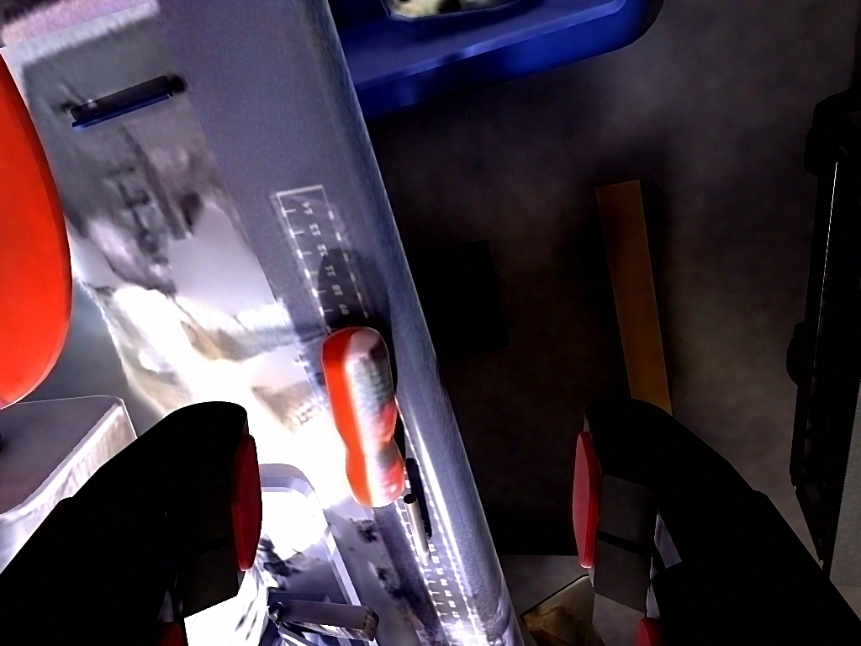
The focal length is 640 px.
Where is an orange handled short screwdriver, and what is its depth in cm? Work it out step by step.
Location: (358, 420)
Edges: (334, 422), (396, 410)
Size in pixels = √((396 − 334)² + (422 − 410)²) = 63 px
True size ≈ 2.9 cm
Distance = focal length × true size ÷ size in pixels = 640 × 2.9 ÷ 63 = 29.5 cm
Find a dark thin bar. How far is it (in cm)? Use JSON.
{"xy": [147, 103], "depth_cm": 26.0}
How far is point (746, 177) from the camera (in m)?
0.944
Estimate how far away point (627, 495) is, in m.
0.163
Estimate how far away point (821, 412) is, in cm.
79.8
